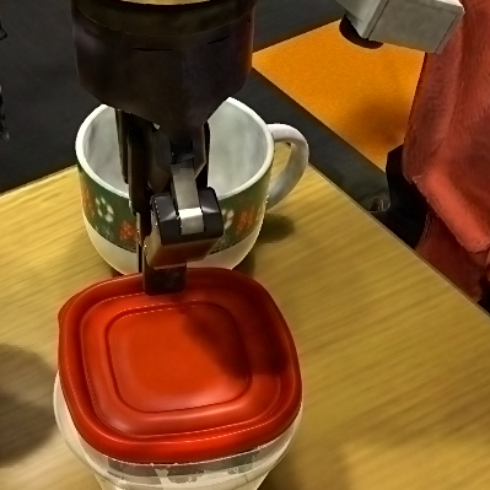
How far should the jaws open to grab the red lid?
11cm

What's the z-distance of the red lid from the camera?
49cm

